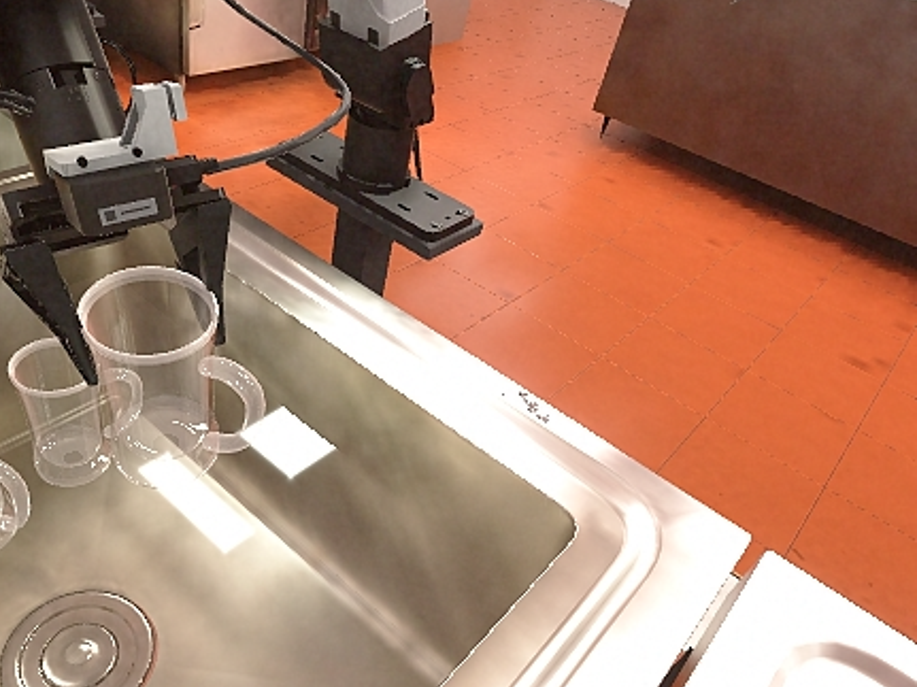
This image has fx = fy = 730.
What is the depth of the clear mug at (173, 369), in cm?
46.2
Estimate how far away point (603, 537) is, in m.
0.43
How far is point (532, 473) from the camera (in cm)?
46.1
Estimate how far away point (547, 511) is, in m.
0.45
